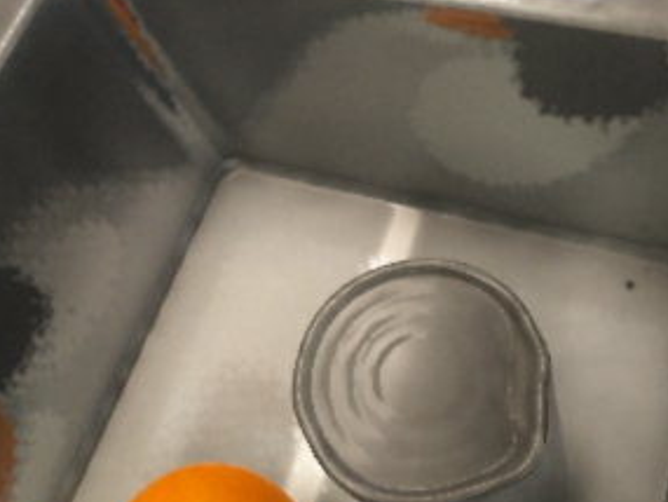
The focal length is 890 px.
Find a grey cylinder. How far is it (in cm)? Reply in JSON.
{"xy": [465, 484], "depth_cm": 13.6}
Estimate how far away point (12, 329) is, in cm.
19.2
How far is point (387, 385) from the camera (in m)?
0.145
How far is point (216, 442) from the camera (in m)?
0.208
